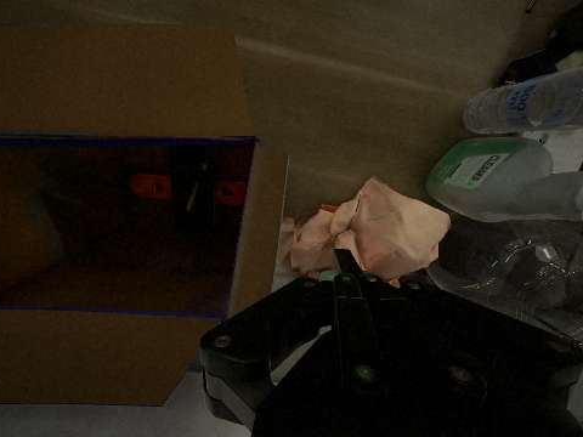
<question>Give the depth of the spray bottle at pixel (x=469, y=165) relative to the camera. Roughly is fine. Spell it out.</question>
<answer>Thirty-five centimetres</answer>
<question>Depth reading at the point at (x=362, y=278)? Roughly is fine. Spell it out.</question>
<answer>Twelve centimetres</answer>
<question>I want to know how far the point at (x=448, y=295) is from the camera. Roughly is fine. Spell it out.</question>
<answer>Eleven centimetres</answer>
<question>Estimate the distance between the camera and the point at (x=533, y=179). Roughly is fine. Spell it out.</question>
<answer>Twenty-eight centimetres</answer>
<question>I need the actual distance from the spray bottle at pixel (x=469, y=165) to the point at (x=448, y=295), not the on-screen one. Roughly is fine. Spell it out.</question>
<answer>Thirty-one centimetres</answer>
